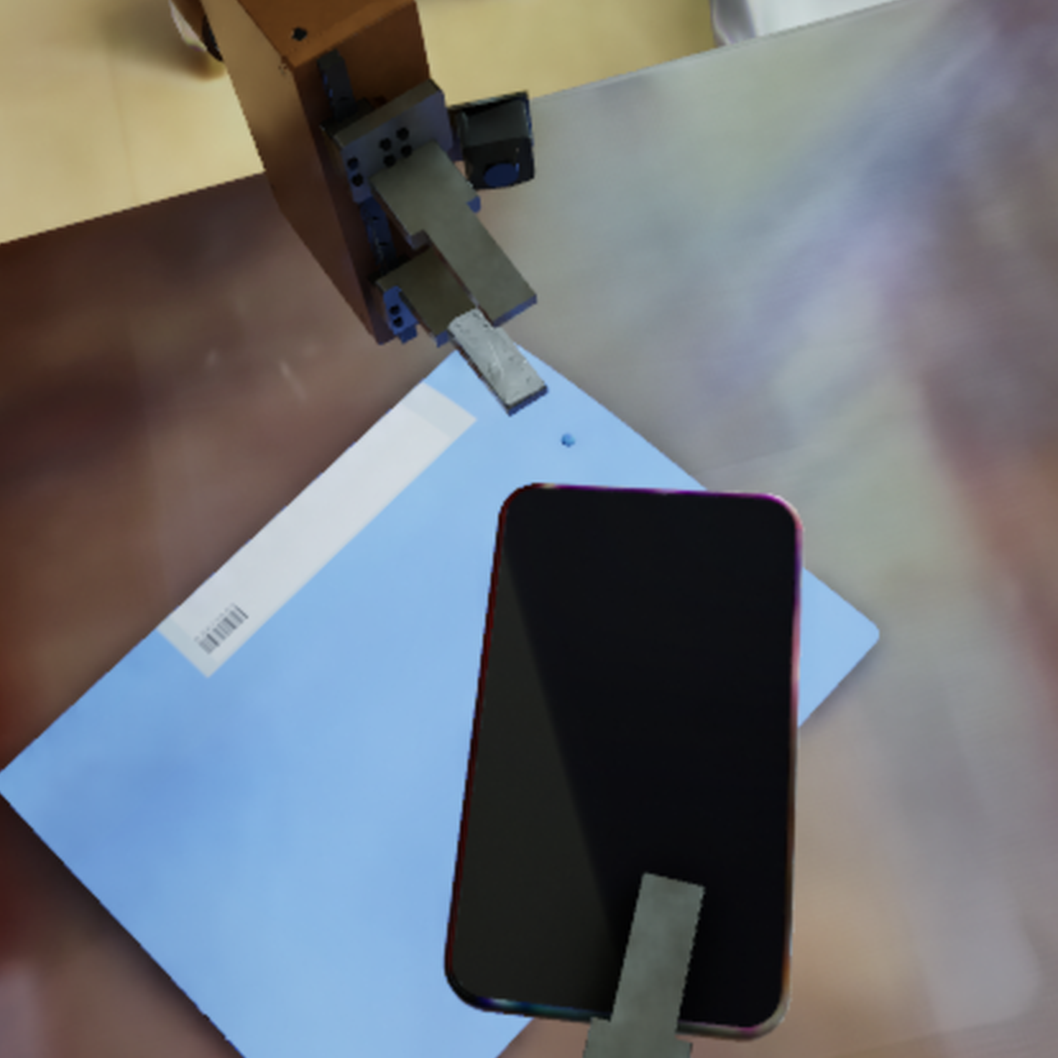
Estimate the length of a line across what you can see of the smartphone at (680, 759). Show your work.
True size ≈ 9.0 cm
Edges: (470, 734), (796, 773)
Size in pixels = sqrt((796 - 470)^2 + (773 - 734)^2) = 328 px
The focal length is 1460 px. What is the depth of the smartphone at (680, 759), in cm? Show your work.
Distance = focal length * true size / size in pixels = 1460 * 9.0 / 328 = 40.1 cm
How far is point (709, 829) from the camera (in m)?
0.396
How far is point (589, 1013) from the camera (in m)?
0.380
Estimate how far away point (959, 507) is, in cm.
65.4
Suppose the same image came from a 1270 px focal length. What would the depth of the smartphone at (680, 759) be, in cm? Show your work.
Distance = focal length * true size / size in pixels = 1270 * 9.0 / 328 = 34.8 cm
